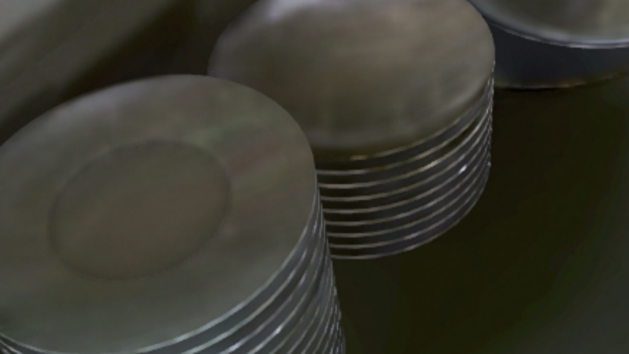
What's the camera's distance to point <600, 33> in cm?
roughly 50.5cm
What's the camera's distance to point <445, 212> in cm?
roughly 41.3cm
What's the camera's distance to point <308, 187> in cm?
roughly 30.1cm
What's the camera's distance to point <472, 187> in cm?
roughly 42.2cm
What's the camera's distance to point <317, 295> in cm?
roughly 32.3cm
